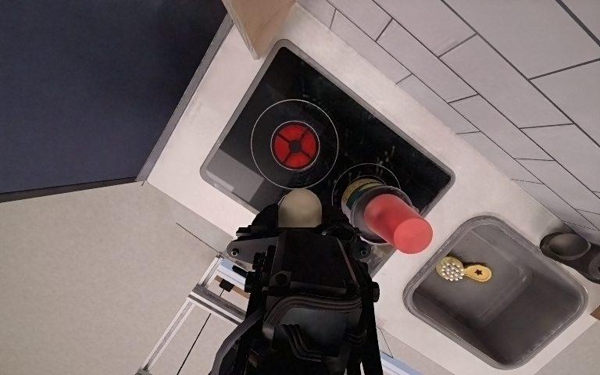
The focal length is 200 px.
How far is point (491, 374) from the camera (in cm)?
32.5
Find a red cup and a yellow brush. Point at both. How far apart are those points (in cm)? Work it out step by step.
Red cup: pixel (412, 237), depth ≈ 15.6 cm
Yellow brush: pixel (455, 269), depth ≈ 33.2 cm
Gap in the image plane ≈ 19.6 cm
Depth gap = 33.2 - 15.6 = 17.6 cm
Distance = √(gap in the image plane² + depth gap²) = √(19.6² + 17.6²) = 26.3 cm
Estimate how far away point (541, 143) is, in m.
0.178
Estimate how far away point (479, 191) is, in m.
0.264
